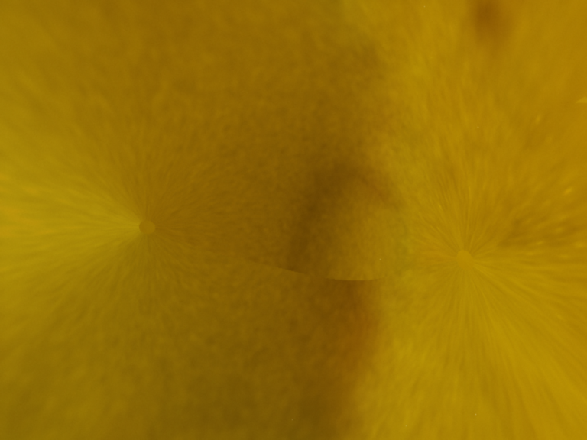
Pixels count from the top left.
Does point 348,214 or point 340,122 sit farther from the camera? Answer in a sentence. Of point 348,214 and point 340,122, the one sitting further away is point 348,214.
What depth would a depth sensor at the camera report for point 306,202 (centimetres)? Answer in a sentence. The picture puts point 306,202 at a depth of 15.8 cm.
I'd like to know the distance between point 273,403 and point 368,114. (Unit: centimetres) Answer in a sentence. The 3D distance between point 273,403 and point 368,114 comes to 16.6 cm.
